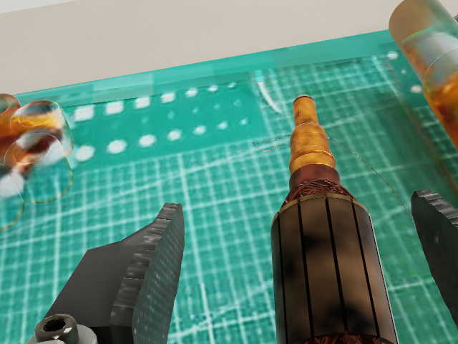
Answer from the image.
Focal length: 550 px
Input: how far is the rotor at pixel (334, 261) off the gripper centerline, left or right?
Output: 12 millimeters right.
Input: What offset, measured in the gripper's frame, separates the fingertips from the spot at (214, 331)?
Output: 22 millimeters left / 48 millimeters down / 20 millimeters forward.
Input: Self-check: in my camera frame, up or down to aim at the rotor at pixel (334, 261)?
Output: Down.
Input: Which side of the fingers is the spot at (376, 119) on, and how far over?
Output: 42 millimeters right.
Input: If the hand keeps moving straight where it points, how far until the fingertips are level with the rotor at pixel (334, 261)?
Output: 8 millimeters.
Input: Does the hand's line of travel pass the spot at (373, 189) at a distance of 50 millimeters or less?
Output: Yes.
